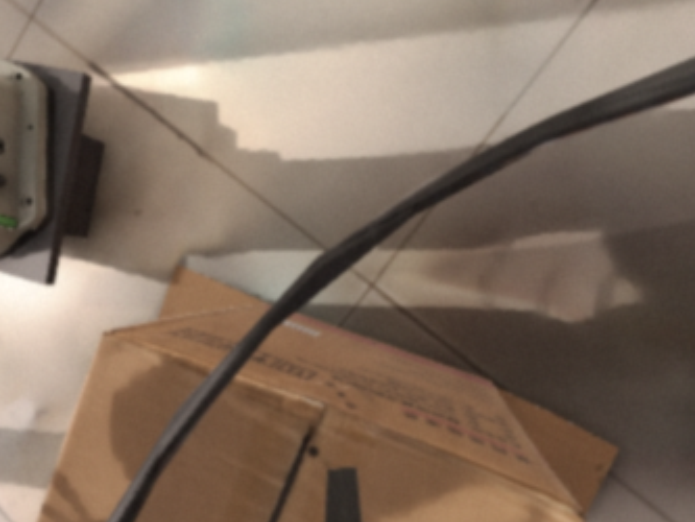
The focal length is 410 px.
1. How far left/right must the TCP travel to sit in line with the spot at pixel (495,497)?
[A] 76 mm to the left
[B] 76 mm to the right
B
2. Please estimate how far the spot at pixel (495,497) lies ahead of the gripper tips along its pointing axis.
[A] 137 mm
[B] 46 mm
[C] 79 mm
B
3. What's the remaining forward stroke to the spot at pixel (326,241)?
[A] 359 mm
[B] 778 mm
A
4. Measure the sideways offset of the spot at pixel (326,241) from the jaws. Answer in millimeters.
12 mm to the left.
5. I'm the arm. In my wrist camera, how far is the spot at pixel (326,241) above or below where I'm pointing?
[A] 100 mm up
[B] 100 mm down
A
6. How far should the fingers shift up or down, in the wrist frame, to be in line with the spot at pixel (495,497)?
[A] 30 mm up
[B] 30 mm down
B
